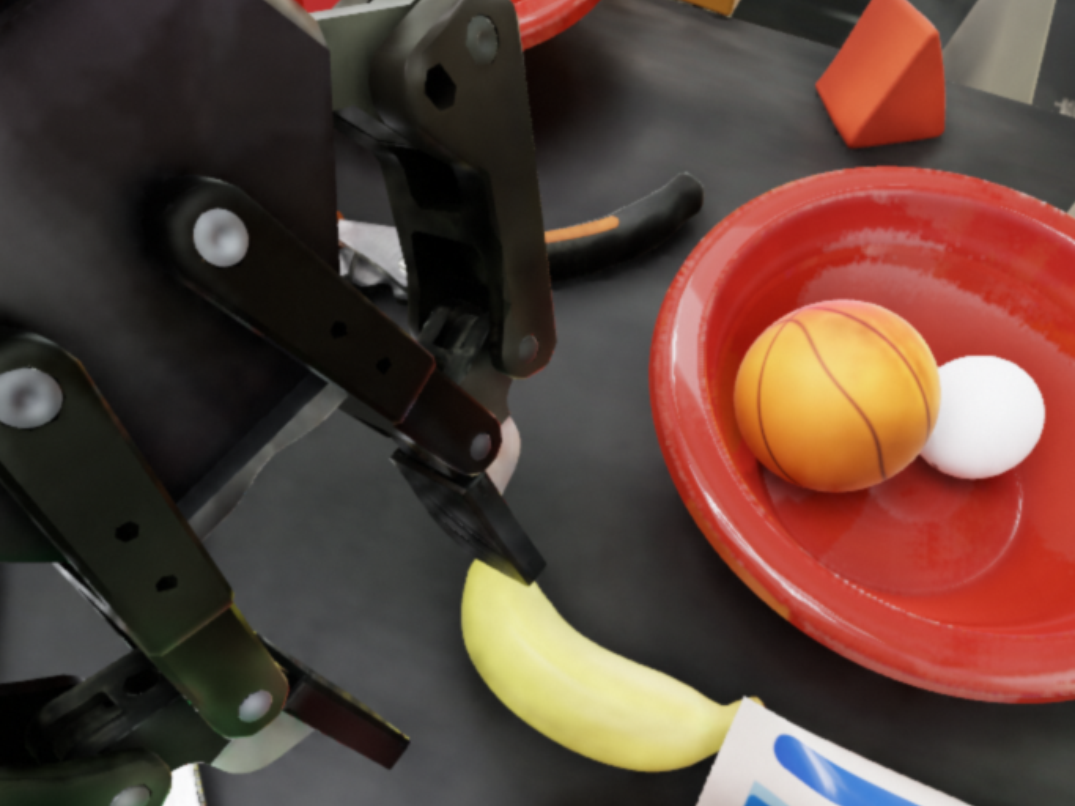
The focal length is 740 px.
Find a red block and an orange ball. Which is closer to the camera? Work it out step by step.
Red block: pixel (901, 98), depth ≈ 31.1 cm
Orange ball: pixel (803, 424), depth ≈ 20.7 cm
Depths: 20.7 < 31.1
Closer to the camera: orange ball
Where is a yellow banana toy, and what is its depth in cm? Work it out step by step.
Pixel: (546, 666)
Edge pixels: (461, 614), (710, 755)
Size in pixels = √((710 - 461)² + (755 - 614)²) = 286 px
Real size ≈ 7.7 cm
Distance = focal length · real size / size in pixels = 740 · 7.7 / 286 = 19.9 cm
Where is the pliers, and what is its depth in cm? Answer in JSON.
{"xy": [562, 249], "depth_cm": 26.9}
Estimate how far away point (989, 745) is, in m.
0.22
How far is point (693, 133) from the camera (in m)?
0.33
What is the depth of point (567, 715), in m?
0.19
